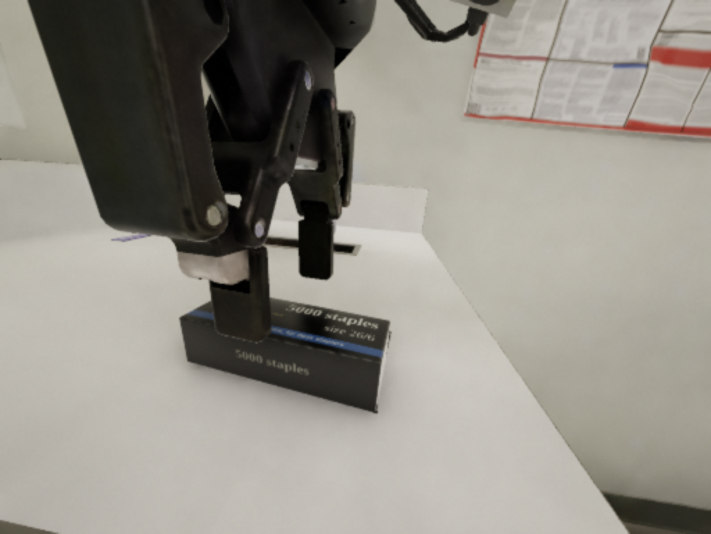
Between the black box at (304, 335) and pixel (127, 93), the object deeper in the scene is the black box at (304, 335).
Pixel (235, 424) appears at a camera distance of 11.1 centimetres.
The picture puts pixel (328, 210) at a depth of 15.3 centimetres.
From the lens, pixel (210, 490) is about 8.8 centimetres away.
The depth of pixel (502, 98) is 52.1 centimetres.
